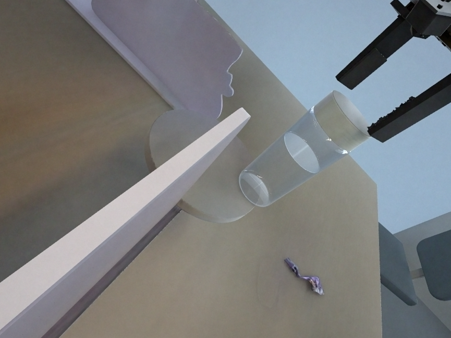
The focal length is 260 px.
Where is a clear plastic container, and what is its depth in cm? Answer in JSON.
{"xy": [288, 152], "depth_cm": 32.0}
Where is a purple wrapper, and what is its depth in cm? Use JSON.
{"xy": [318, 287], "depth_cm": 59.8}
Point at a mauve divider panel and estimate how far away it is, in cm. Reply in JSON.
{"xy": [17, 323], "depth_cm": 6.3}
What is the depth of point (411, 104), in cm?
23.6
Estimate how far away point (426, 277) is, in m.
1.553
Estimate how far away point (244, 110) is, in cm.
17.2
